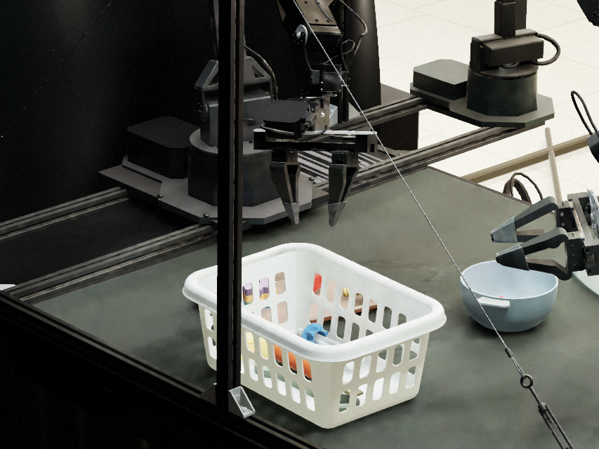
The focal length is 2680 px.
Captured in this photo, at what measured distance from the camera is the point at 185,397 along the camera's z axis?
3.07 metres

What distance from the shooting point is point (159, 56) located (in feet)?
12.14

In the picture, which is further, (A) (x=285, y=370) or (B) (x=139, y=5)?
(B) (x=139, y=5)

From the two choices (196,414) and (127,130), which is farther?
(127,130)

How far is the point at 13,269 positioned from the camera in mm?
3425

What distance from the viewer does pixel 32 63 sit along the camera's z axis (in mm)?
3476

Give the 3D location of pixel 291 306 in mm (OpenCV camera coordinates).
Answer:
(-10, 99, 3224)

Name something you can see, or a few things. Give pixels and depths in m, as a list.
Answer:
- white basket (376, 372): 3.009 m

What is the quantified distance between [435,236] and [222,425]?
0.62 m

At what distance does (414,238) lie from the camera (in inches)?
139.03

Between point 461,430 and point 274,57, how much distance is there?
957 mm

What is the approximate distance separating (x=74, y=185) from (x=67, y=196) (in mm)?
20

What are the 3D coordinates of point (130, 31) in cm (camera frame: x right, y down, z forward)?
(-23.1, -26.4, 365.3)

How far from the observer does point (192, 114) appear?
149.09 inches

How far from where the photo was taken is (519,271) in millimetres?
3328

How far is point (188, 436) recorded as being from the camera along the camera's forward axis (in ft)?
10.21

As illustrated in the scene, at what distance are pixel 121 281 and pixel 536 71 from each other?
821 millimetres

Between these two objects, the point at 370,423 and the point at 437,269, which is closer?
the point at 370,423
